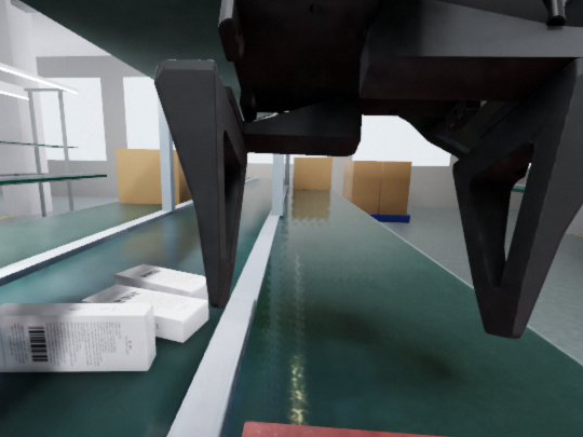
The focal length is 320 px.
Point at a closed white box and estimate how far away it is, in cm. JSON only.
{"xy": [86, 344], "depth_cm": 32.2}
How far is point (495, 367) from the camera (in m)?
0.341
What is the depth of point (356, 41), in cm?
11.3
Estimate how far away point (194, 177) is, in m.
0.100
